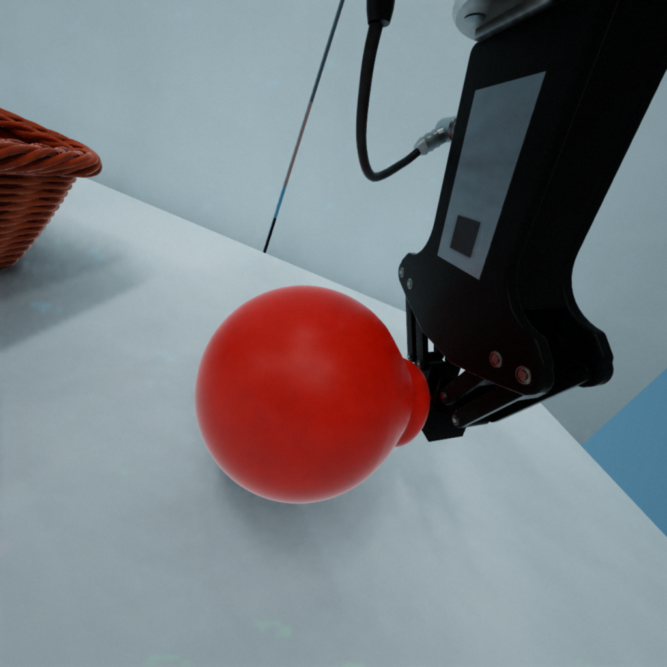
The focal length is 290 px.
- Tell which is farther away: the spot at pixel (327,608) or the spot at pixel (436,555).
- The spot at pixel (436,555)
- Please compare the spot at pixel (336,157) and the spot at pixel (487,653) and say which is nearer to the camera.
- The spot at pixel (487,653)
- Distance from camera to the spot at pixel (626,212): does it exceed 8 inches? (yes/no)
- Yes
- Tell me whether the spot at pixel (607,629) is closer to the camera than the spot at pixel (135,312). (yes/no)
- Yes
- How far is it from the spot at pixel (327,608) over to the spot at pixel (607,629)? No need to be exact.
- 6 inches
